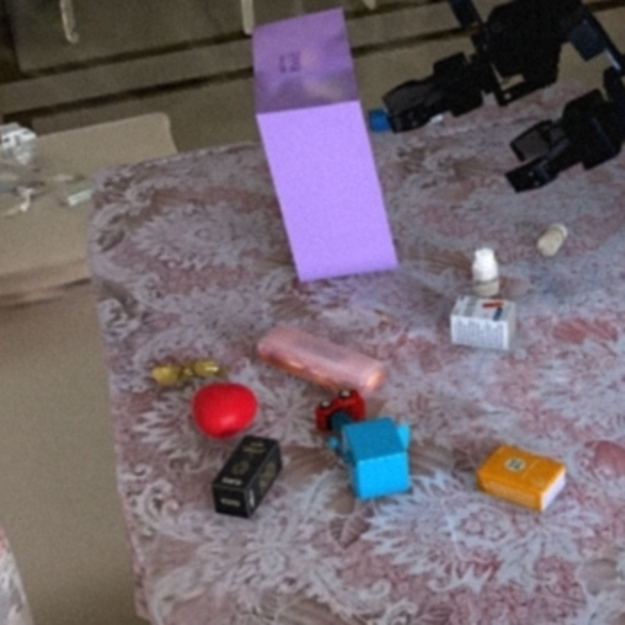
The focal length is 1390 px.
Which object has the greater depth, the black carton at pixel (244, 482) or the surface at (345, 189)? Format: JSON
Answer: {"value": "surface at (345, 189)"}
Which object has the greater depth, the purple shoe box at pixel (345, 226) or the blue pencil sharpener at pixel (371, 473)? Format: JSON
Answer: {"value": "purple shoe box"}
Which object has the greater depth, the small orange box at pixel (530, 490) or the small white medicine carton at pixel (492, 316)? Format: JSON
Answer: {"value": "small white medicine carton"}
Which object has the greater depth, the surface at (540, 505) or the surface at (300, 247)? Format: JSON
Answer: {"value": "surface at (300, 247)"}
Which object has the greater depth, the surface at (356, 428) or the surface at (261, 93)? Format: JSON
Answer: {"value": "surface at (261, 93)"}
Give the depth of the surface at (535, 55) relative to the camera. Use metres. Format: JSON
Answer: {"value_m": 1.86}
